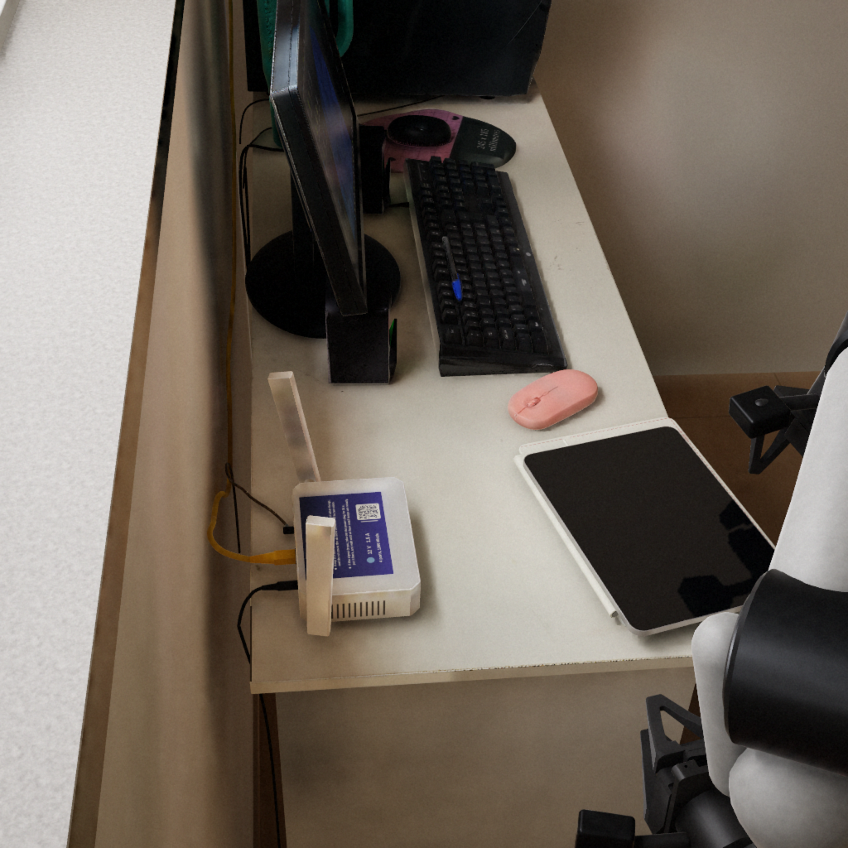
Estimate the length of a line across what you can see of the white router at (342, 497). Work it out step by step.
Real span ≈ 10.9 cm
Edges: (292, 505), (404, 489)
Span in the image = √((404 - 292)² + (505 - 489)²) = 113 px
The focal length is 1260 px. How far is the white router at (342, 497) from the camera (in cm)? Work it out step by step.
Distance from the camera = focal length · real span / span in the image = 1260 · 10.9 / 113 = 121.5 cm
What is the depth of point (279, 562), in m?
1.16
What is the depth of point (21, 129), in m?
1.01
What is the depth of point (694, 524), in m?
1.22
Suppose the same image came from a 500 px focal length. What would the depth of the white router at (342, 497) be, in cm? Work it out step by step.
Distance from the camera = focal length · real span / span in the image = 500 · 10.9 / 113 = 48.2 cm
